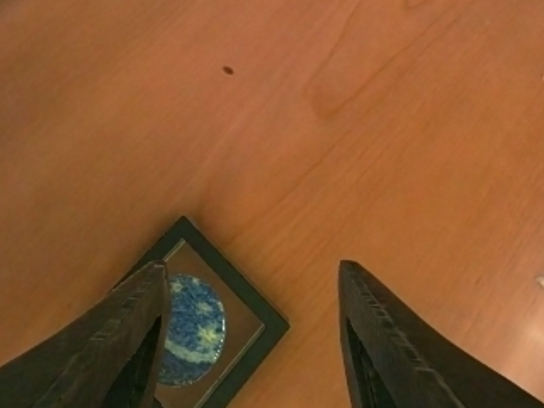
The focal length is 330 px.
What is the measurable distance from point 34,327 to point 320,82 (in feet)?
0.629

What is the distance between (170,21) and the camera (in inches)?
7.17

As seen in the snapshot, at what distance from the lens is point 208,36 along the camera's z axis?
182 mm

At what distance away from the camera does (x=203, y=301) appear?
0.528 ft

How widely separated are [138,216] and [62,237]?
0.040 metres

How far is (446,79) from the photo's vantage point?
0.182 metres

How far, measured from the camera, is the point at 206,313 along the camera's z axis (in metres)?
0.161

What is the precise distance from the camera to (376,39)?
0.599 ft

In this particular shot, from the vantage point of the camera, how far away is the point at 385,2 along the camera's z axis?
7.24 inches

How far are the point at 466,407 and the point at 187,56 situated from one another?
0.191 meters

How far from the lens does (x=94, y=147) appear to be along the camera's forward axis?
17.8cm

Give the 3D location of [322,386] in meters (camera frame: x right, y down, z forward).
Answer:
(0.022, 0.075, 0.174)

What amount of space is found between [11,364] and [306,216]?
0.137m

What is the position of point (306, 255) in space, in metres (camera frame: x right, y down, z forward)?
(0.017, 0.020, 0.176)

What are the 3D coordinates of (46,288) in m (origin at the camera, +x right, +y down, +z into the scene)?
(-0.112, 0.036, 0.174)

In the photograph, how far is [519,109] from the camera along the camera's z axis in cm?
18.1
